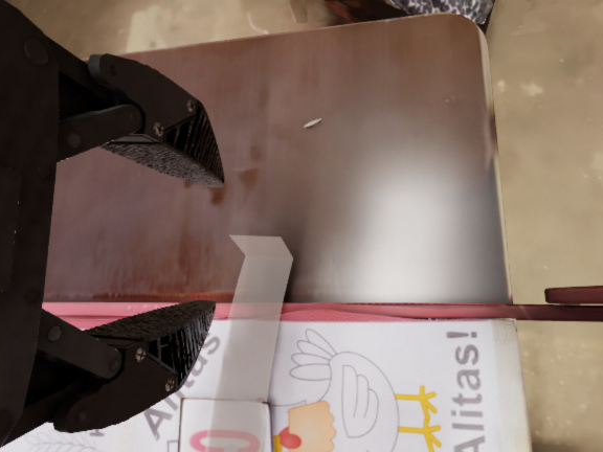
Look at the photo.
depth of the framed price sign board @ (372, 361) Approximately 0.279 m.
Along the viewing direction, how far away is the white price card @ (196, 431)? Depth: 0.307 m.
I wonder if the point at (325, 161) is further away from the camera than the clear tape strip @ (245, 415). Reply YES or NO. YES
Is it the case that the point at (42, 212) lies farther from the camera than the point at (82, 361)? Reply YES or NO. NO
What's the distance from my viewpoint to the point at (16, 403)? The point at (16, 403) sits about 0.072 m away.
